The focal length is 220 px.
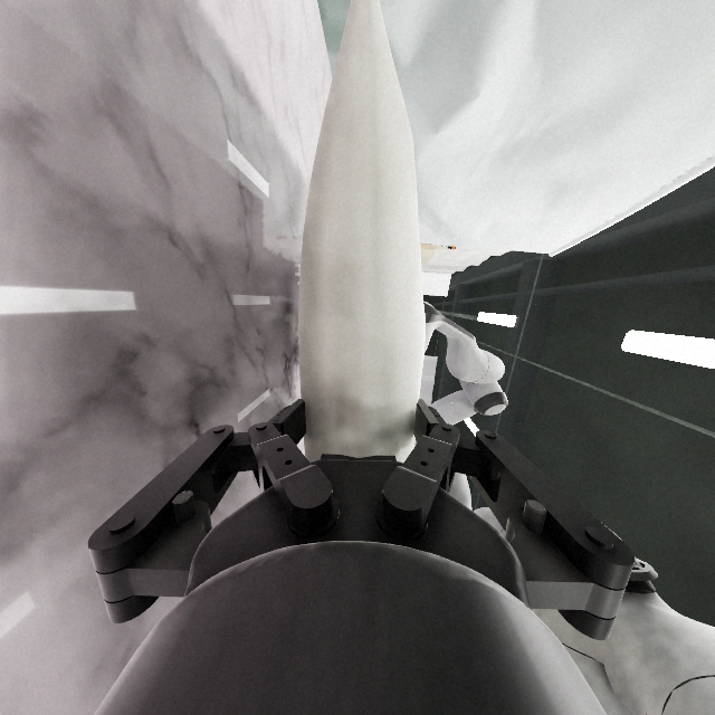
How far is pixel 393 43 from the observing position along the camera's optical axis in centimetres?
48.0

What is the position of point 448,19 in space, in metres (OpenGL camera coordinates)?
(0.184, 0.683, -0.441)

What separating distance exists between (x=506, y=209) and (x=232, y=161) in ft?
3.921

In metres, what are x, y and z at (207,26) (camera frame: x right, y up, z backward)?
(-0.085, 0.187, -0.123)

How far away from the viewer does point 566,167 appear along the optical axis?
2.416ft

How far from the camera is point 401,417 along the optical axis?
125 millimetres

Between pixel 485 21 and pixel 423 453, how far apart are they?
0.817m

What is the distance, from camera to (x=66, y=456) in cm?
8.1

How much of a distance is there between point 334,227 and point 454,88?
80.5cm

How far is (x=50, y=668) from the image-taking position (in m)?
0.082

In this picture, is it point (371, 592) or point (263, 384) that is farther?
point (263, 384)

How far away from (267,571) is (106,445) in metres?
0.117

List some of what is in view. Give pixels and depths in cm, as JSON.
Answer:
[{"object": "white pillow", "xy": [368, 413], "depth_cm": 11.4}]

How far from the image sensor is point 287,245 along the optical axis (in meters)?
0.255

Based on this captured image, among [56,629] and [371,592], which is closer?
[371,592]

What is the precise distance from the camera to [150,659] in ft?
0.082

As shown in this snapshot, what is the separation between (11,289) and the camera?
6.6cm

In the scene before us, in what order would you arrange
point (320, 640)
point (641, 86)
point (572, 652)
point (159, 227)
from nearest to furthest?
1. point (320, 640)
2. point (159, 227)
3. point (572, 652)
4. point (641, 86)
